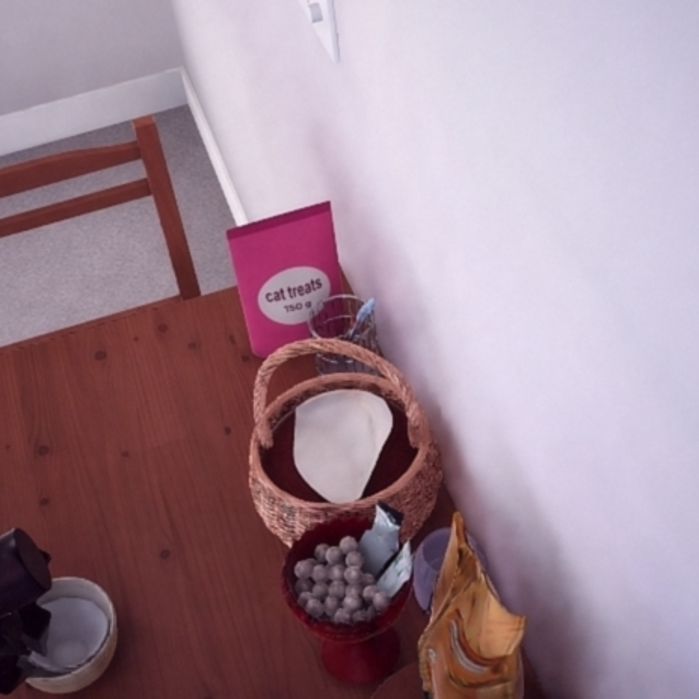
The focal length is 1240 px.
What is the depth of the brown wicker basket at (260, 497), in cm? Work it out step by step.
Physical size ≈ 19.0 cm
Edge pixels: (250, 445), (434, 437)
Apparent size = √((434 − 250)² + (445 − 437)²) = 184 px
Depth = focal length × physical size ÷ apparent size = 1240 × 19.0 ÷ 184 = 128.0 cm
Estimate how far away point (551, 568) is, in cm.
103.7
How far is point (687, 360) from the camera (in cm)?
64.2
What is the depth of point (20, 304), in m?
2.767
